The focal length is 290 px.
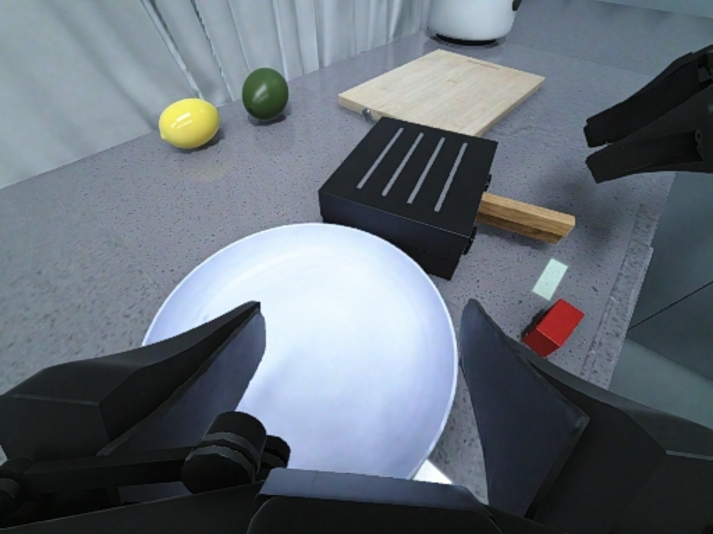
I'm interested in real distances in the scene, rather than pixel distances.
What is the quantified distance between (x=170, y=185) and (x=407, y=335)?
1.113 ft

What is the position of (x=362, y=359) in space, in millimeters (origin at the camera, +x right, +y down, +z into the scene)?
(5, 72, 222)

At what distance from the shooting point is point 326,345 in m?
0.228

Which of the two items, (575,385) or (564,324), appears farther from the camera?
(564,324)

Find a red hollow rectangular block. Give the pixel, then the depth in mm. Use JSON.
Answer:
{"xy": [566, 321], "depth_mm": 222}

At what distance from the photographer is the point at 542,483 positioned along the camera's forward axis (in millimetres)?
67

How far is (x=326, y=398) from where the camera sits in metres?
0.205

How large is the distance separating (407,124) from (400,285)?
198mm

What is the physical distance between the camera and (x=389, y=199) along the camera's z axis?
0.249 meters

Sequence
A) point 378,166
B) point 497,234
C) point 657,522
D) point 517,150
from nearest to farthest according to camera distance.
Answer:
point 657,522 < point 378,166 < point 497,234 < point 517,150

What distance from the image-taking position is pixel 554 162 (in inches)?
15.65

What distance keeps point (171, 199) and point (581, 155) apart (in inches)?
21.70

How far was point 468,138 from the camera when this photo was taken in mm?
313

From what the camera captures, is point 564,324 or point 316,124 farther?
point 316,124

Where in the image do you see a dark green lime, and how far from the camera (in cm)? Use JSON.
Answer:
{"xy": [268, 99], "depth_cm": 41.7}

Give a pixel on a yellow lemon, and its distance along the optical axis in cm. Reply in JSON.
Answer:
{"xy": [187, 134], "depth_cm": 37.6}

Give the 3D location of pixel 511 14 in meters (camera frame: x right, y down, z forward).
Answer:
(0.355, -0.578, 0.654)

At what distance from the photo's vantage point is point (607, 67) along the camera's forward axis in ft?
2.033

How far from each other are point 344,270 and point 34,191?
40.0cm

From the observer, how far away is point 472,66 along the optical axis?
0.568m
